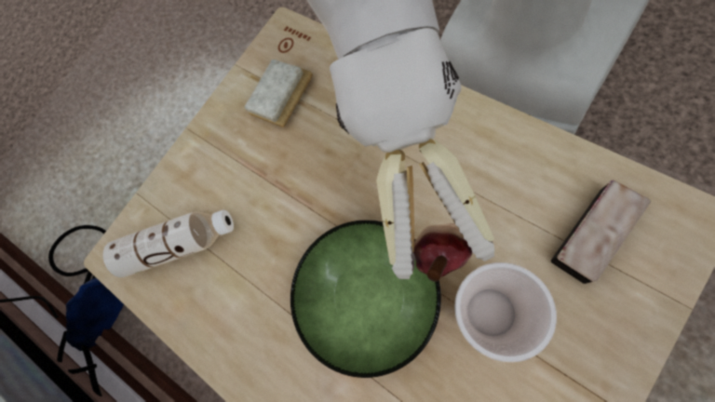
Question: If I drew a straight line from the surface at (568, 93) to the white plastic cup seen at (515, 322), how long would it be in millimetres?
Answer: 533

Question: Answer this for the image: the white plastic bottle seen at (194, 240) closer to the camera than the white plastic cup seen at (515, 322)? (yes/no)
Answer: No

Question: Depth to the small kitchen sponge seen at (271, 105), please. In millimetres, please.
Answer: 663

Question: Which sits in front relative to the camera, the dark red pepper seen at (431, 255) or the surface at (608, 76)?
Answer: dark red pepper seen at (431, 255)

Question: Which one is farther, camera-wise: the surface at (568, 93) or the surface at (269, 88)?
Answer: surface at (568, 93)

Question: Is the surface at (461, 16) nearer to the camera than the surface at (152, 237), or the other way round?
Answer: surface at (152, 237)

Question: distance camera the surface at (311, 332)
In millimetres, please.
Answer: 532

